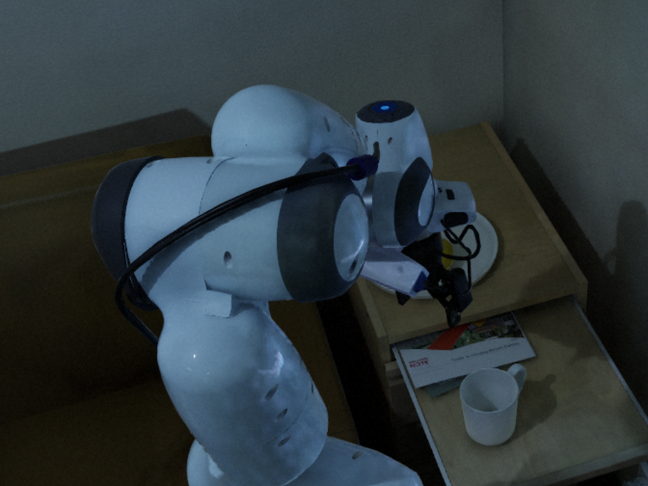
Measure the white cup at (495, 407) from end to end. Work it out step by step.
Actual size: about 11.8 cm
Edge pixels: (490, 368), (501, 442)
Size in the image = sqrt((501 - 490)^2 + (442 - 368)^2) = 75 px
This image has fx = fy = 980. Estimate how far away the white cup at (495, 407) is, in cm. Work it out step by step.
Depth = focal length * actual size / size in the image = 980 * 11.8 / 75 = 154.2 cm
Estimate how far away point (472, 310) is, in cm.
173.6
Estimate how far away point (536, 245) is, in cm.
184.7
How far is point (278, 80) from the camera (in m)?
2.13
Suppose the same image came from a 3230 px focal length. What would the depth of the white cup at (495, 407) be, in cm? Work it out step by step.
Depth = focal length * actual size / size in the image = 3230 * 11.8 / 75 = 508.2 cm
